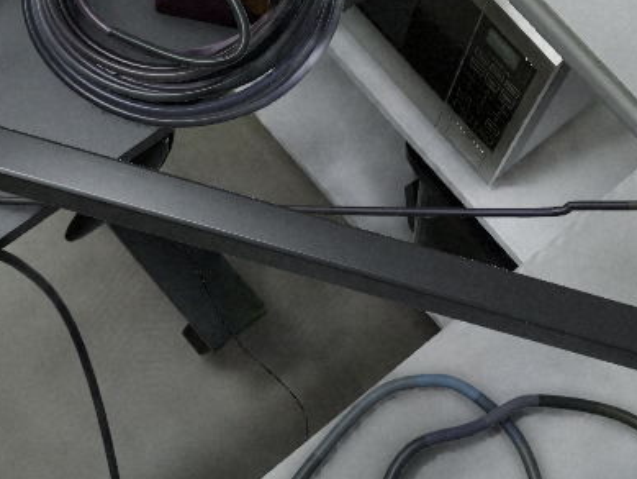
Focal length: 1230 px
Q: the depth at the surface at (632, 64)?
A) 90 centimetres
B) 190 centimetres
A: A) 90 centimetres
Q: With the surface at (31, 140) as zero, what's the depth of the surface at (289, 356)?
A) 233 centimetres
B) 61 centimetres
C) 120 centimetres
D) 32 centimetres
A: C) 120 centimetres
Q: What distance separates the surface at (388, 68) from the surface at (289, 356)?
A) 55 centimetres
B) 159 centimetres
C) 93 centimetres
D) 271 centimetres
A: A) 55 centimetres
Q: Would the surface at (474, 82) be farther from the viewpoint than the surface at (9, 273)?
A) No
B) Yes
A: A) No
